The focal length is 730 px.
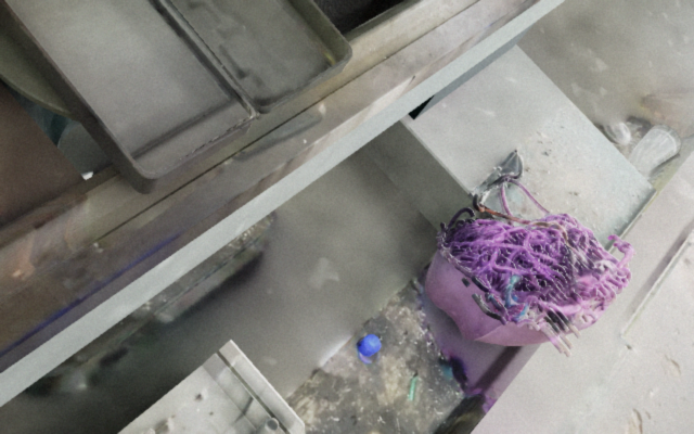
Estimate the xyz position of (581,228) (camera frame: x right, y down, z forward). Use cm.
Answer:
(35.5, 1.7, 110.7)

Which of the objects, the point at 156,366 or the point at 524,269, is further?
the point at 524,269

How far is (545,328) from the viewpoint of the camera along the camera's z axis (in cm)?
98.5

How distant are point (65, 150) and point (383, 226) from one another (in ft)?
1.611

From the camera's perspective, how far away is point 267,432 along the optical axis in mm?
716

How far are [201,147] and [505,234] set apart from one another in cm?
61.5

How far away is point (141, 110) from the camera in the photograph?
0.533m

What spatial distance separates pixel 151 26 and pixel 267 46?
0.311ft

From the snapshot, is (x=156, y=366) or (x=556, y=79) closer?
(x=156, y=366)

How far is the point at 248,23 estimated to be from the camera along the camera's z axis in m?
0.613

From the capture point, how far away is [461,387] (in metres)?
1.100

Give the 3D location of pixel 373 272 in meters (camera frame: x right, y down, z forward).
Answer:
(0.041, 0.086, 1.132)

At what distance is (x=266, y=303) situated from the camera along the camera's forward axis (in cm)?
103.8

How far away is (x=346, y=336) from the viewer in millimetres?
1063

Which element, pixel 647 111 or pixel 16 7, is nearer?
pixel 16 7

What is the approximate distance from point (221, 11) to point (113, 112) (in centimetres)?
14.2

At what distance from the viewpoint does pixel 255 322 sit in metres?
1.018
